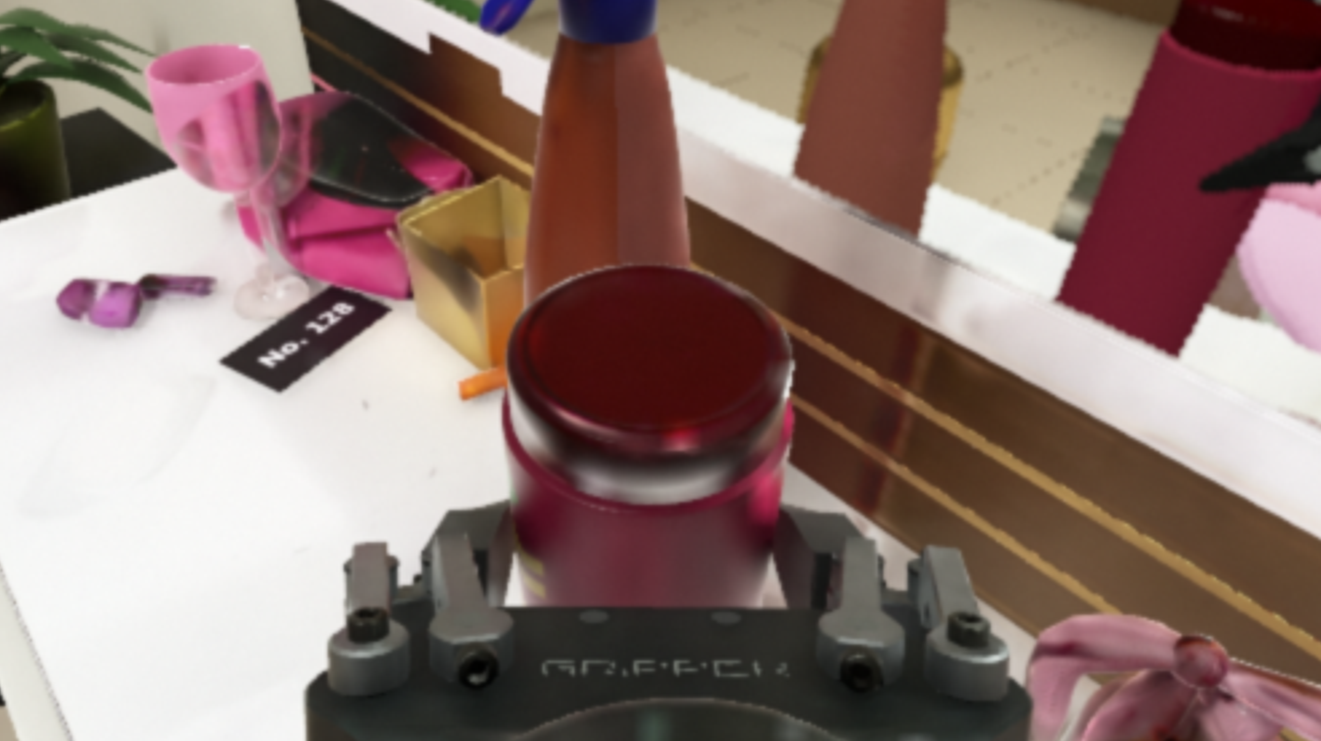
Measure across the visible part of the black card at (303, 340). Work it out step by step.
Real size ≈ 8.4 cm
Edges: (247, 378), (367, 298)
Apparent size = √((367 - 247)² + (378 - 298)²) = 144 px
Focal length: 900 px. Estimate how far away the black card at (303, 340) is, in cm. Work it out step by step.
Depth = focal length × real size / apparent size = 900 × 8.4 / 144 = 52.5 cm
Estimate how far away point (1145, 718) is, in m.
0.245
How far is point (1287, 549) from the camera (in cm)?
26.9
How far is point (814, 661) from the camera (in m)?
0.123
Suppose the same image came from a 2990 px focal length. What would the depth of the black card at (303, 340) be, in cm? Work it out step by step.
Depth = focal length × real size / apparent size = 2990 × 8.4 / 144 = 174.4 cm
